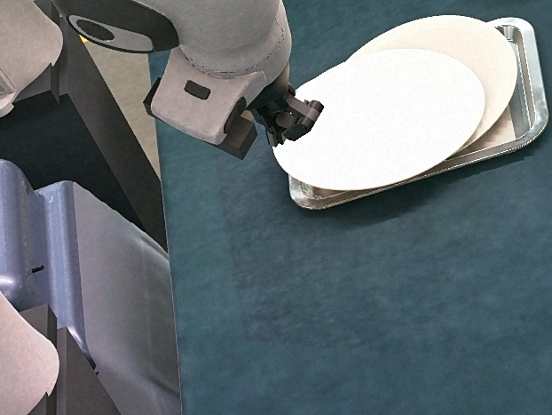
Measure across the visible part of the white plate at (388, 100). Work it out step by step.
True size: about 20.9 cm
Opposite edges: (274, 154), (481, 85)
Size in pixels = sqrt((481 - 274)^2 + (154 - 85)^2) = 218 px
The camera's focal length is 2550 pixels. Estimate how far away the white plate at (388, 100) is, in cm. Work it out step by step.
Distance = focal length * true size / size in pixels = 2550 * 20.9 / 218 = 244.5 cm
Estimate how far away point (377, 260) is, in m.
2.348
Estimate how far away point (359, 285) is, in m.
2.333
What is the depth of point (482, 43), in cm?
248.0
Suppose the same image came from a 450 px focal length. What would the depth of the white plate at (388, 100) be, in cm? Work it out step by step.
Distance = focal length * true size / size in pixels = 450 * 20.9 / 218 = 43.1 cm
